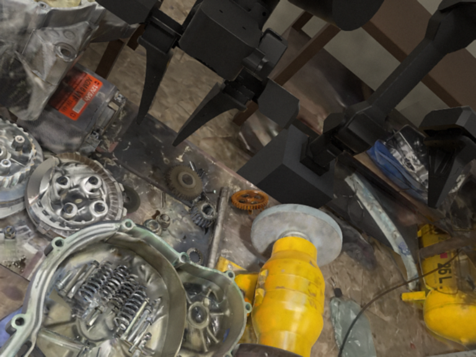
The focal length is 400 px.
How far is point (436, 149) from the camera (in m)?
0.450
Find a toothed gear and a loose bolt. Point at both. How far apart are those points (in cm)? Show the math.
Toothed gear: at (181, 188), depth ≈ 60.9 cm
Loose bolt: at (77, 275), depth ≈ 40.1 cm
Gap across the image ≈ 11.0 cm
Depth gap = 60.9 − 40.1 = 20.8 cm
Distance = √(gap across the image² + depth gap²) = √(11.0² + 20.8²) = 23.5 cm
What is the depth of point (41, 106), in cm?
44.3
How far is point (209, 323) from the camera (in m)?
0.438
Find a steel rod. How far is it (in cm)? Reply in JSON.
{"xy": [225, 199], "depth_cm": 65.0}
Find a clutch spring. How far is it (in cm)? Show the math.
Location: (121, 274)
Opposite edges: (101, 297), (126, 266)
Size in pixels = √((126 − 101)² + (297 − 266)²) = 40 px
Actual size ≈ 3.9 cm
Depth = focal length × actual size ÷ size in pixels = 400 × 3.9 ÷ 40 = 39.0 cm
